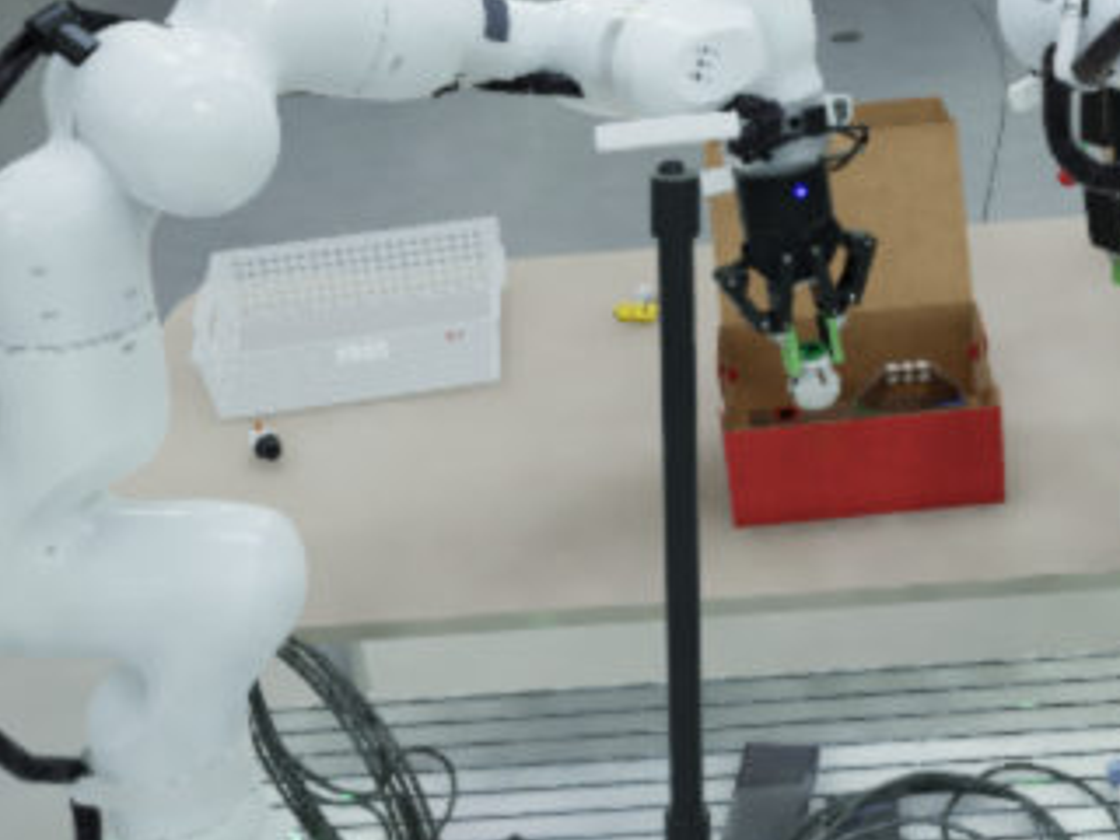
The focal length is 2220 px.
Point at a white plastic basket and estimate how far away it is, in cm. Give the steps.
Location: (372, 362)
Endpoints: (196, 338), (500, 299)
Size in pixels = sqrt((500 - 196)**2 + (338 - 299)**2) = 306 px
Physical size ~ 31.0 cm
Distance = focal length * physical size / size in pixels = 2220 * 31.0 / 306 = 224.9 cm
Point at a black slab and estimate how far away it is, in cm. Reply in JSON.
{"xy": [757, 792], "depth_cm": 179.6}
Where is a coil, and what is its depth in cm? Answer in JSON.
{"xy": [939, 778], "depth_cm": 176.8}
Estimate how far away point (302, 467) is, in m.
2.01
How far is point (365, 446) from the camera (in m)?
2.03
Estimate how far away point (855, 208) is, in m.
1.95
